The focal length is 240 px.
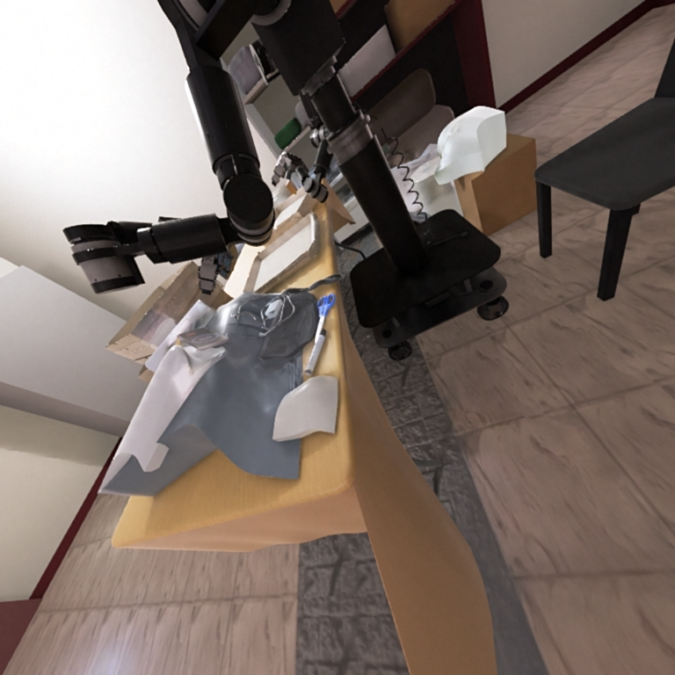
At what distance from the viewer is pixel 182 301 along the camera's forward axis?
0.84 metres

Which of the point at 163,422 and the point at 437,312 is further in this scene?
the point at 437,312

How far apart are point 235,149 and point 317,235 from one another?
0.64 meters

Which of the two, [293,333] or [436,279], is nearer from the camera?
[293,333]

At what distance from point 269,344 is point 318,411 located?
10.04 inches

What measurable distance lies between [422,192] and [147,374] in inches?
72.78

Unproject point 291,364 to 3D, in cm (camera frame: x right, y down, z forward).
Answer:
(-11.4, 6.6, 59.5)

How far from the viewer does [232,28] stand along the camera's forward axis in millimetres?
367

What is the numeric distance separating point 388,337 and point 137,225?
1007mm

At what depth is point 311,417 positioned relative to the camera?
44.6cm

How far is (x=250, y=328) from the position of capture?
679 millimetres

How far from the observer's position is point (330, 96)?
718 millimetres

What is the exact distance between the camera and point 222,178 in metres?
0.40

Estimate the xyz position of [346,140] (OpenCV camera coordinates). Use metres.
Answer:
(0.029, -0.629, 0.769)

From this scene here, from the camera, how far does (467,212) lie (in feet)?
5.20

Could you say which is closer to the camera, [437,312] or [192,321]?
[192,321]

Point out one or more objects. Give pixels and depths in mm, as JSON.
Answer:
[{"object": "black chair", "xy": [627, 147], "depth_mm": 782}, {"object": "open cardboard tray", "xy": [142, 325], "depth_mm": 746}]

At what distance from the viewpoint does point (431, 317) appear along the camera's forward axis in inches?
44.80
